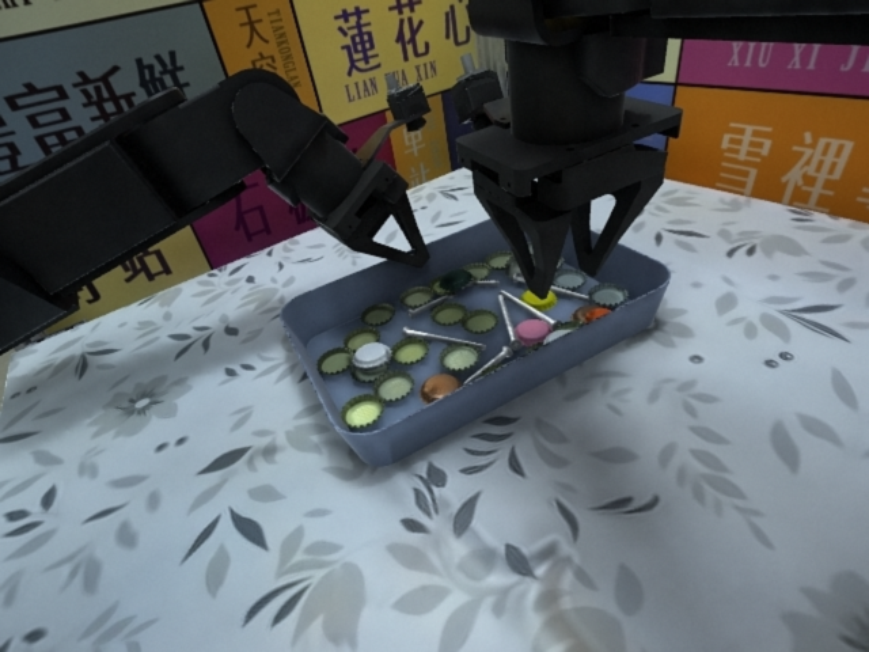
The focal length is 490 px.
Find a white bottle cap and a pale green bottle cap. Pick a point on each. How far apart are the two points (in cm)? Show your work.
White bottle cap: pixel (375, 355), depth ≈ 37.8 cm
Pale green bottle cap: pixel (462, 359), depth ≈ 37.6 cm
Offset in the image plane ≈ 6.7 cm
Depth offset = 37.8 - 37.6 = 0.2 cm
Distance = sqrt(offset in the image plane^2 + depth offset^2) = sqrt(6.7^2 + 0.2^2) = 6.7 cm
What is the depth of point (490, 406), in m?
0.327
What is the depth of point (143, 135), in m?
0.316
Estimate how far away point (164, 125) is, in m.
0.315
